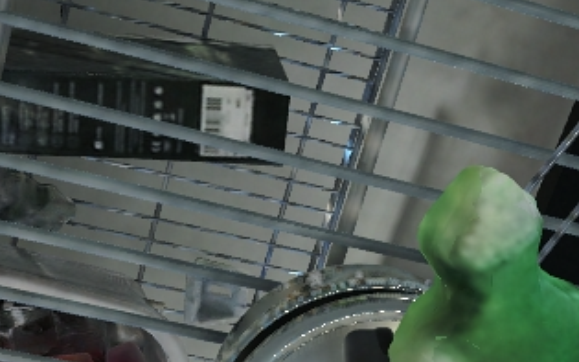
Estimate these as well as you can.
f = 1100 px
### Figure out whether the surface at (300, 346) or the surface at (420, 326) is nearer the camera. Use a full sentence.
Of the surface at (420, 326) and the surface at (300, 346), the camera is closer to the surface at (420, 326).

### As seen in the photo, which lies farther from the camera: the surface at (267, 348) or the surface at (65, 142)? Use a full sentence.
Of the surface at (267, 348) and the surface at (65, 142), the one sitting further away is the surface at (65, 142).

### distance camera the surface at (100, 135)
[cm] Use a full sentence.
The surface at (100, 135) sits 78.6 centimetres from the camera.

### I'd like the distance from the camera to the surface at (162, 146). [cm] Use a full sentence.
Along the camera's viewing axis, the surface at (162, 146) is 79.5 centimetres out.

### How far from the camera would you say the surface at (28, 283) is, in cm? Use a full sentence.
The camera depth at the surface at (28, 283) is 79.3 centimetres.

